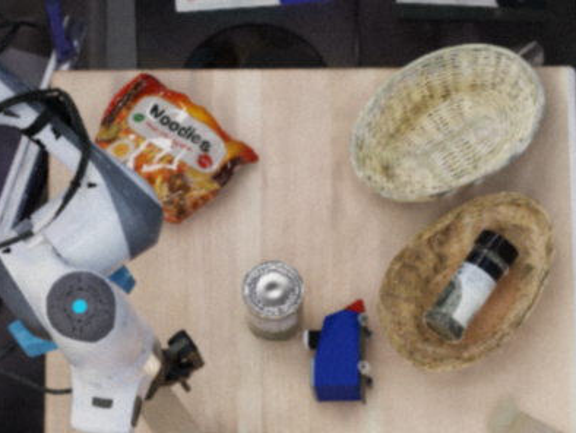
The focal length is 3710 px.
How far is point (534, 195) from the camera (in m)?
4.192
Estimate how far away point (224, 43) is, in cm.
502.7
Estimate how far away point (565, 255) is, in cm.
417.1
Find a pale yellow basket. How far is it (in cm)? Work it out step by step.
Position in the image: (481, 123)
Opposite edges: (353, 168), (538, 76)
Apparent span = √((538 − 353)² + (168 − 76)²) = 207 px
True span ≈ 23.6 cm
Distance from the camera = focal length × true span ÷ apparent span = 3710 × 23.6 ÷ 207 = 423.0 cm
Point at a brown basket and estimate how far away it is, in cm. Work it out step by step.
Position in the image: (484, 318)
Opposite edges: (397, 351), (542, 206)
Apparent span = √((542 − 397)² + (351 − 206)²) = 205 px
True span ≈ 23.4 cm
Distance from the camera = focal length × true span ÷ apparent span = 3710 × 23.4 ÷ 205 = 423.5 cm
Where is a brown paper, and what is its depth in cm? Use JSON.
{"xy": [165, 410], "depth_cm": 399.4}
